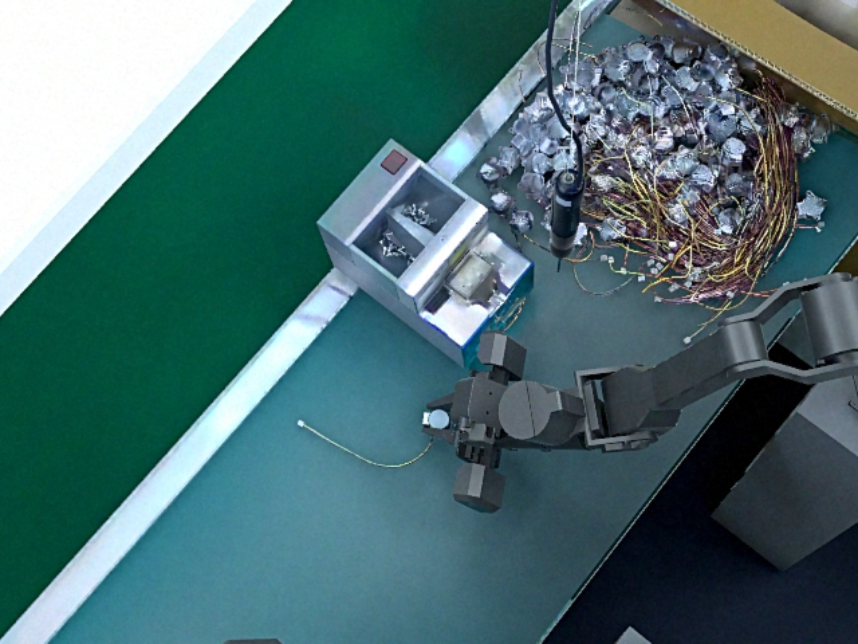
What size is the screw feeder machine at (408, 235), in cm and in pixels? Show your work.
True size ≈ 23.3 cm
Endpoints: (347, 186), (509, 317)
Size in the image = √((509 − 347)² + (317 − 186)²) = 208 px
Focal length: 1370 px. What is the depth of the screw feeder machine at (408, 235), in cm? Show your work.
Distance = focal length × true size / size in the image = 1370 × 23.3 / 208 = 153.5 cm
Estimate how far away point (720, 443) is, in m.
2.240
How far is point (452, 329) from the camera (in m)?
1.466
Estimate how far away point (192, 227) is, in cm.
162.2
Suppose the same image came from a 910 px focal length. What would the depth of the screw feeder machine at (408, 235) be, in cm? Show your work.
Distance = focal length × true size / size in the image = 910 × 23.3 / 208 = 101.9 cm
